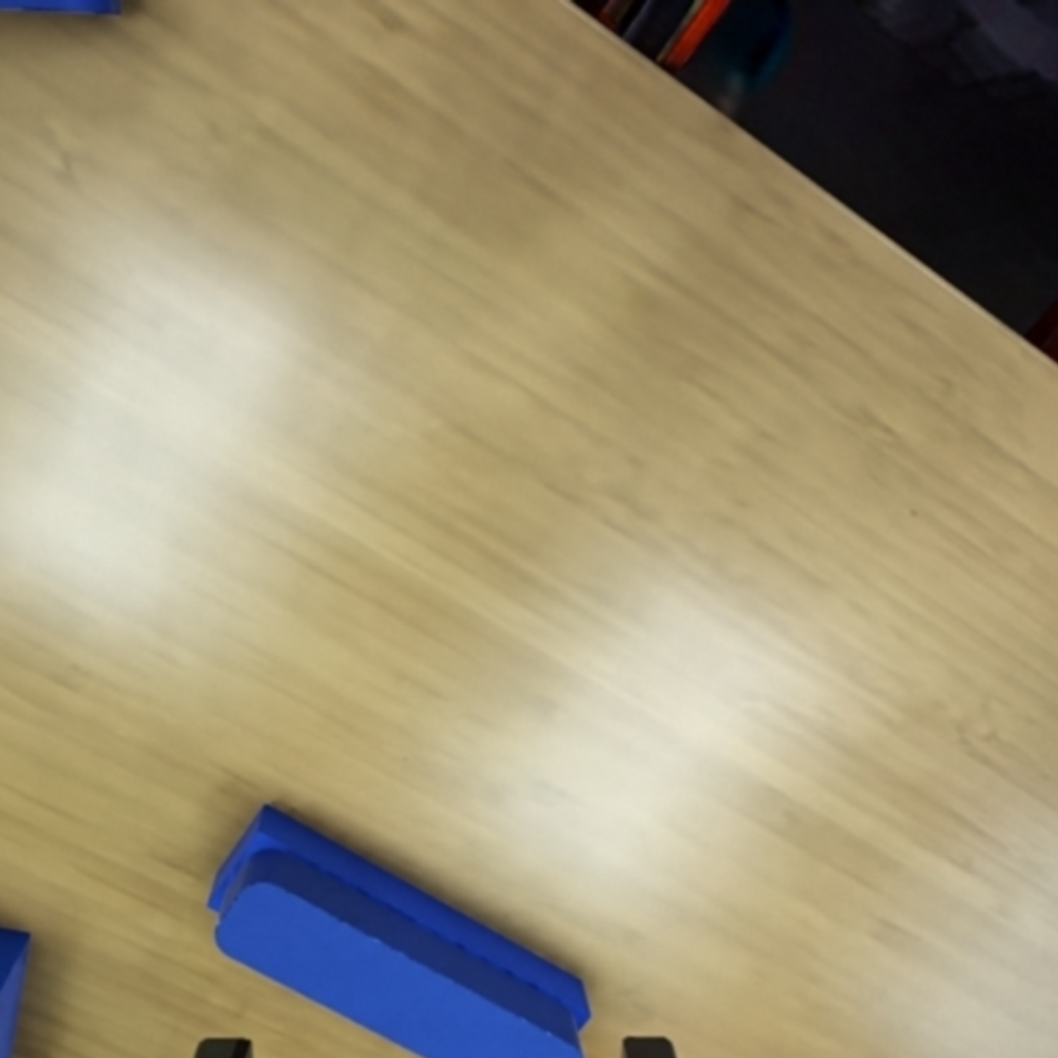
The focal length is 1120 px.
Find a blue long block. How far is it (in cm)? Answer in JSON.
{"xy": [316, 903], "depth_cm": 32.8}
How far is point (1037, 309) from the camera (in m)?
0.405
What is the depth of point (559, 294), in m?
0.314
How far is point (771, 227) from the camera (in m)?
0.313
